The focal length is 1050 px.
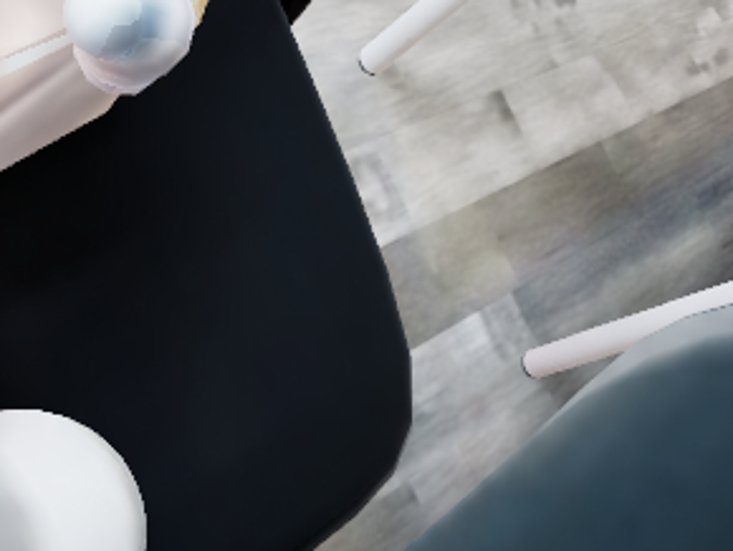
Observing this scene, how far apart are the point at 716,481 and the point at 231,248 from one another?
0.220 m

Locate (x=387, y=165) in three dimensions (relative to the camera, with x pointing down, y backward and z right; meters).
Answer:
(-0.108, -1.047, 0.021)

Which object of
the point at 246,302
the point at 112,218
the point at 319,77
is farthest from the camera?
the point at 319,77

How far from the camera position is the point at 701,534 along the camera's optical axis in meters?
0.190

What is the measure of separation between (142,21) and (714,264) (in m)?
1.205

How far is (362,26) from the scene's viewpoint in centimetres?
108.4

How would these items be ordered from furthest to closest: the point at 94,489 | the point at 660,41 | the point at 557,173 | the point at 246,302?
the point at 660,41
the point at 557,173
the point at 246,302
the point at 94,489

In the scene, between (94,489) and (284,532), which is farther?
(284,532)

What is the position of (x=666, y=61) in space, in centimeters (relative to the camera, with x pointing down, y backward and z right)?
(-27.2, -137.9, 38.2)

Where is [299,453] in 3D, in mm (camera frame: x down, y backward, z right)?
(65, -378, -24)

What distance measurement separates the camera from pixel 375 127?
1.053 m

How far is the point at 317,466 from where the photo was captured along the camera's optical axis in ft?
1.251

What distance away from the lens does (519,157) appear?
116.3 cm

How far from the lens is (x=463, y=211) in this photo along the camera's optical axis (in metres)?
1.089

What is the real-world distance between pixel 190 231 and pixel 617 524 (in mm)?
215

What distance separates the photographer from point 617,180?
125.1 cm

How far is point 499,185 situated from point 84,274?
32.53 inches

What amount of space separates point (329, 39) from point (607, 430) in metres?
0.861

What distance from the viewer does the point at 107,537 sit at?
0.265 meters

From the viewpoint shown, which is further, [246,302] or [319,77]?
[319,77]

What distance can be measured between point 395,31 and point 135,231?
0.698m

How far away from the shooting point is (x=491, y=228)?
1.105 meters

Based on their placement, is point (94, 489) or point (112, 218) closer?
point (94, 489)
